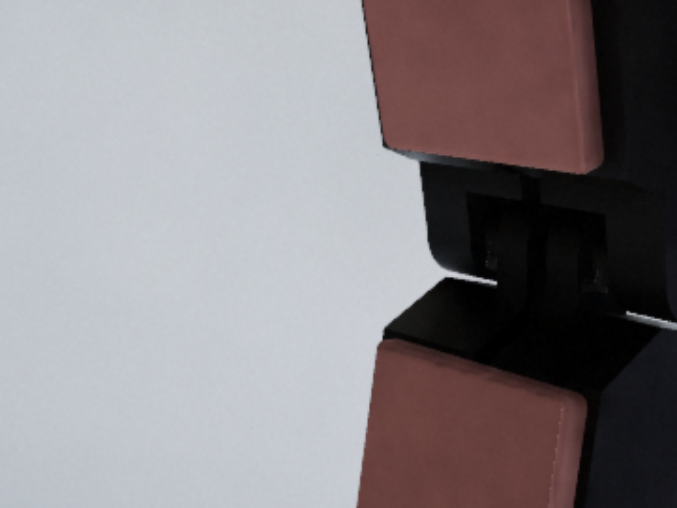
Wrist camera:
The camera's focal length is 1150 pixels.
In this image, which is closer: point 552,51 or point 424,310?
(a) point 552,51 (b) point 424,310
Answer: (a) point 552,51
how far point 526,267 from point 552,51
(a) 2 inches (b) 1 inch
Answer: (b) 1 inch
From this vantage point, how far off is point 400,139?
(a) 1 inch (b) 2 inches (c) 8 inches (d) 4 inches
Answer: (d) 4 inches
